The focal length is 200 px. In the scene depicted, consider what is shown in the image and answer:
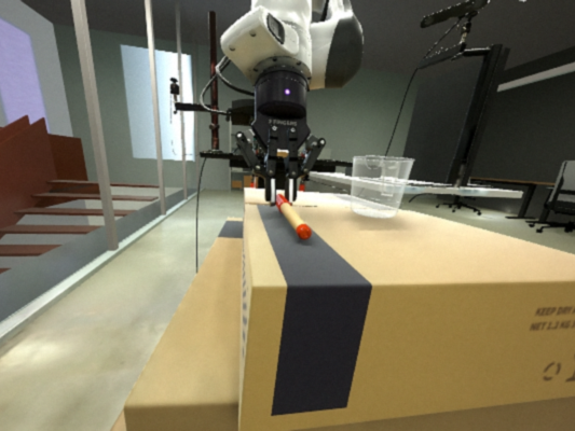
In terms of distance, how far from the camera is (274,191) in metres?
0.276

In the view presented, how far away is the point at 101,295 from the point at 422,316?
4.965 feet

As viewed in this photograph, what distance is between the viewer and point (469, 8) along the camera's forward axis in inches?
27.31

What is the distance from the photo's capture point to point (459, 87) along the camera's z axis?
1.000 metres

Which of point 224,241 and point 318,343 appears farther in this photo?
point 224,241

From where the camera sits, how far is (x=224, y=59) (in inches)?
13.59

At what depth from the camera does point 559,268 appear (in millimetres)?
180

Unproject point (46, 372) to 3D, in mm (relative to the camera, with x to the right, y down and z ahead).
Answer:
(-878, 571, 659)

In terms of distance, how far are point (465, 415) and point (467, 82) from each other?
1263 mm

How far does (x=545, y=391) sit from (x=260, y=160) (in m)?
0.754

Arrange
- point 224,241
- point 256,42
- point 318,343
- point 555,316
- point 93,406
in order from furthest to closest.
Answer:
point 93,406, point 224,241, point 256,42, point 555,316, point 318,343

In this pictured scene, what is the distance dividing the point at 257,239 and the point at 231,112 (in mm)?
266

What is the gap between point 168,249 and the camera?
166.6 cm

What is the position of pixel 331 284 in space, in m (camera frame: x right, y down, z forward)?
(0.024, 0.041, 0.119)

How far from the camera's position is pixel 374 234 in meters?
0.229

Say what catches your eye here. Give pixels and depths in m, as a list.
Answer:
- clear plastic cup (380, 184): 0.288 m
- cardboard box (313, 356): 0.125 m
- marker (292, 220): 0.205 m

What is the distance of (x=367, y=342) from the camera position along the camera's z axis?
132 mm
